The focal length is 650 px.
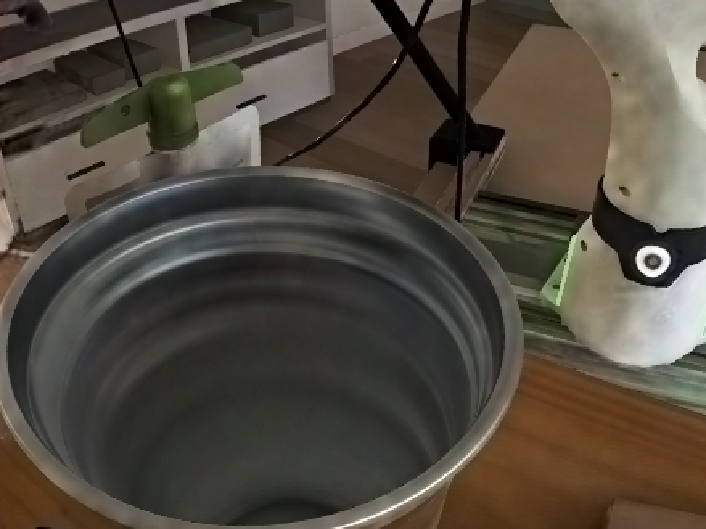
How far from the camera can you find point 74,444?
0.12 m

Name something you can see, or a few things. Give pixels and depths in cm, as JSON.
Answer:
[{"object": "cup", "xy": [319, 436], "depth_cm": 19.7}]

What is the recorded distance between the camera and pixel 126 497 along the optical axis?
0.15 metres

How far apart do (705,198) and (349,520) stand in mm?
471

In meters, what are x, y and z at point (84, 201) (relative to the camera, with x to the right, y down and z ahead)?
(-0.082, -0.017, 0.186)

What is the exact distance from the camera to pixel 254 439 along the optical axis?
0.20 metres

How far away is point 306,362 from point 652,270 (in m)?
0.41

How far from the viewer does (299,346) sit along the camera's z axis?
0.18 meters

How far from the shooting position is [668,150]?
17.27 inches

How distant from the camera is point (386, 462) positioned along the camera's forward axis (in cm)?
18.5

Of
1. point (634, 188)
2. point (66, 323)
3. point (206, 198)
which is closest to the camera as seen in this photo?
point (66, 323)

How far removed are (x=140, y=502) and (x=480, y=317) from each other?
103 mm

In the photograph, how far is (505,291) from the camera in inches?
4.53

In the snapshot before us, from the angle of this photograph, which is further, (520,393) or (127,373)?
(520,393)

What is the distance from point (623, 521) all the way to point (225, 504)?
12.8 centimetres

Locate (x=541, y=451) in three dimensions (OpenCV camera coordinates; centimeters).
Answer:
(6.9, 7.1, 23.0)

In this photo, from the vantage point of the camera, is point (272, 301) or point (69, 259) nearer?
point (69, 259)

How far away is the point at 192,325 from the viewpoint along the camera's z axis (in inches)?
6.55
